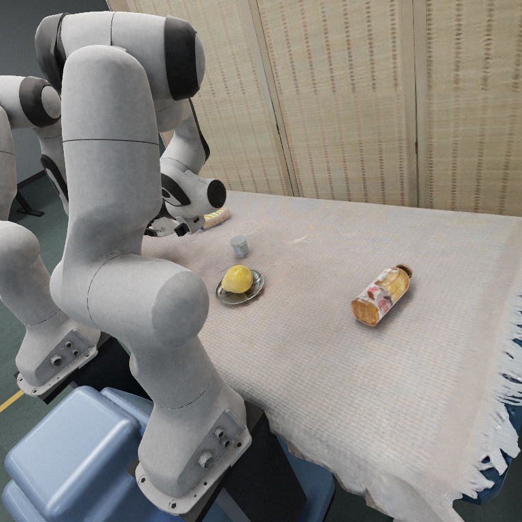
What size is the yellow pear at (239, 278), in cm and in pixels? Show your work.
Actual size: about 7.8 cm
Opposite edges: (222, 280), (252, 278)
Size in the image = sqrt((252 - 222)^2 + (280 - 278)^2) = 30 px
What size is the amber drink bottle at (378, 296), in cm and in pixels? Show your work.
Actual size: about 14.7 cm
Opposite edges: (358, 319), (402, 269)
Size in the image = sqrt((402 - 358)^2 + (319 - 269)^2) = 67 px
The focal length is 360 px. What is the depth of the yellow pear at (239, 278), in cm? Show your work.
Distance from the camera = focal length * actual size / size in the image = 360 * 7.8 / 30 = 93.6 cm
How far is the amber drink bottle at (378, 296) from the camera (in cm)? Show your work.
Distance from the camera = focal length * actual size / size in the image = 360 * 14.7 / 67 = 79.0 cm
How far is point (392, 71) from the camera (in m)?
1.019
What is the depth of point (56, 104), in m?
0.811
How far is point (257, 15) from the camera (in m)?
1.106
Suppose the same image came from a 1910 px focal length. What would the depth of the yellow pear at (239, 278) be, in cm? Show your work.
Distance from the camera = focal length * actual size / size in the image = 1910 * 7.8 / 30 = 496.6 cm
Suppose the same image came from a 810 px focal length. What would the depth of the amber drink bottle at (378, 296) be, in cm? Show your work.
Distance from the camera = focal length * actual size / size in the image = 810 * 14.7 / 67 = 177.7 cm
